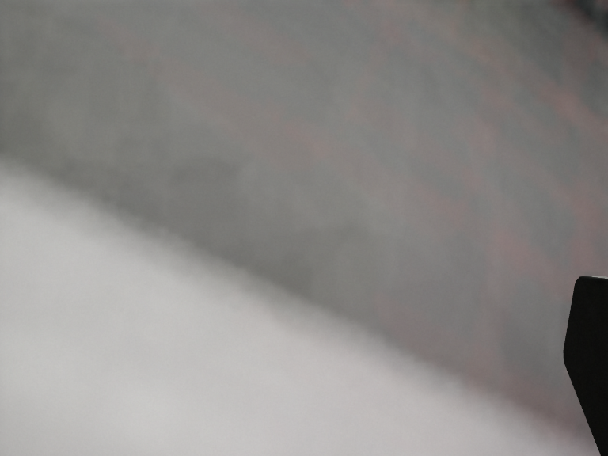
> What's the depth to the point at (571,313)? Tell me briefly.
Its depth is about 0.087 m.
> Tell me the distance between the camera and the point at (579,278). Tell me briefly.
Looks like 0.085 m.
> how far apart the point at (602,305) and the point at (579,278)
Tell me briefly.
Around 0.007 m, point to point.
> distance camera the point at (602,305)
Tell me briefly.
About 0.078 m from the camera.
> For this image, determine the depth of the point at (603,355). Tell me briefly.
Around 0.078 m.
